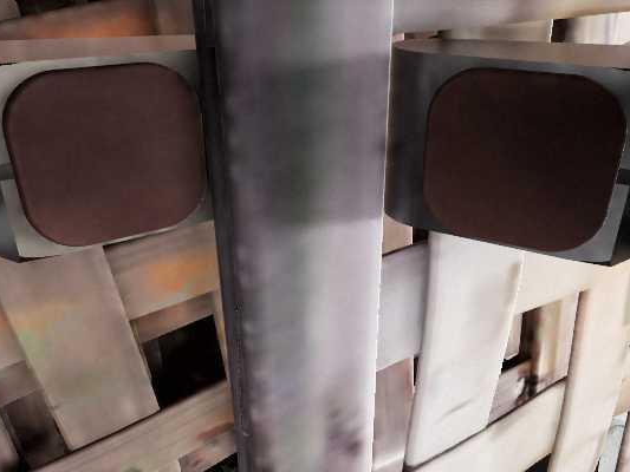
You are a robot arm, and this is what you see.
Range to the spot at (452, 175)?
Maybe 100 mm.
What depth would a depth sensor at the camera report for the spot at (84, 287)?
Somewhere near 205 mm.
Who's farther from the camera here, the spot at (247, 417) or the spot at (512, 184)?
The spot at (247, 417) sits farther back.
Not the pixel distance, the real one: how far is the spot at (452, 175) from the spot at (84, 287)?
~153 mm
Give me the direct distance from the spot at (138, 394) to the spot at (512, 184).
191 mm
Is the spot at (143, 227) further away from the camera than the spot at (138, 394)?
No.
